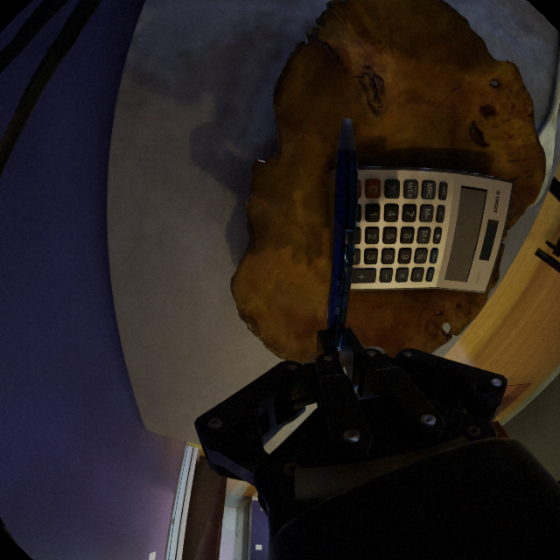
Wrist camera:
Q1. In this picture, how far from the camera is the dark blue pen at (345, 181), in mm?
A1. I'd say 102mm.

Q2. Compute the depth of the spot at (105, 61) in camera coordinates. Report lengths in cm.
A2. Roughly 12.1cm from the viewpoint.

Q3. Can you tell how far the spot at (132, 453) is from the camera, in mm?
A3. About 371mm from the camera.

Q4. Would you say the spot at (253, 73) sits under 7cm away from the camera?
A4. No

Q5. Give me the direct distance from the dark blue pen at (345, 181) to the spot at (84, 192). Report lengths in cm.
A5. The distance is about 21.5cm.

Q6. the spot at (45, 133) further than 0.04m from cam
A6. Yes

